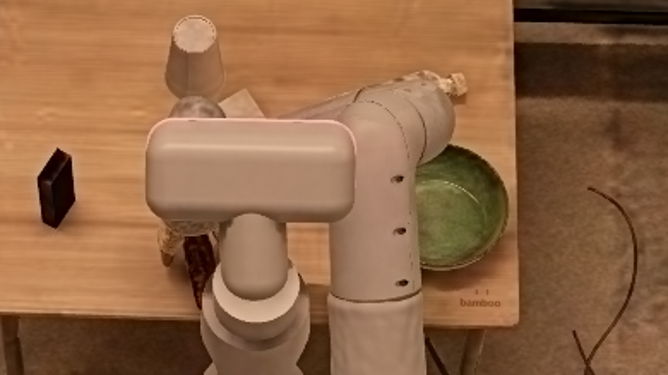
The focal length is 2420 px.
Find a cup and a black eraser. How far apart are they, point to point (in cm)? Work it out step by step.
Cup: at (204, 69), depth ≈ 353.9 cm
Black eraser: at (59, 197), depth ≈ 345.2 cm
Gap in the image plane ≈ 28.3 cm
Depth gap = 353.9 - 345.2 = 8.7 cm
Distance = √(gap in the image plane² + depth gap²) = √(28.3² + 8.7²) = 29.6 cm
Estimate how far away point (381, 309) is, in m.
2.915
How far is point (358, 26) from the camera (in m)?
3.668
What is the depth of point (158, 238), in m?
3.431
